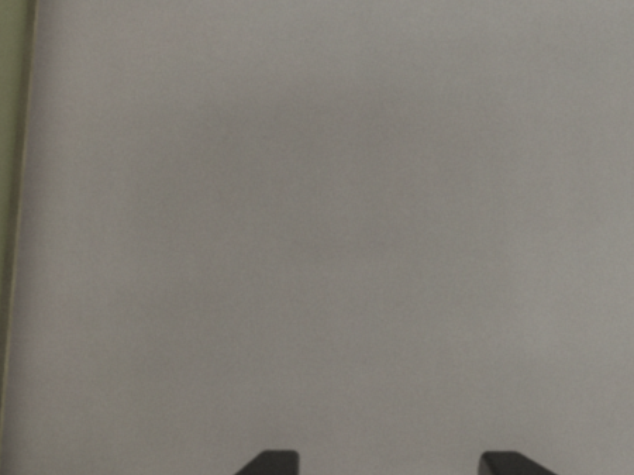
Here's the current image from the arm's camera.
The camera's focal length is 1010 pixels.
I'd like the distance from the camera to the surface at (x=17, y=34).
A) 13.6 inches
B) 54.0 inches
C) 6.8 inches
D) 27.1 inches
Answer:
C) 6.8 inches
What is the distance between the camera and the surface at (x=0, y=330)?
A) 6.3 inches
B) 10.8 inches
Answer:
A) 6.3 inches
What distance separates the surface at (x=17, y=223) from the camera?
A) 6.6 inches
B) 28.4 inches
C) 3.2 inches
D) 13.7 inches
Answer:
A) 6.6 inches
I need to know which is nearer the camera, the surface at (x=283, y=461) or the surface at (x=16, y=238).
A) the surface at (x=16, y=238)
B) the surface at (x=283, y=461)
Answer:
B) the surface at (x=283, y=461)
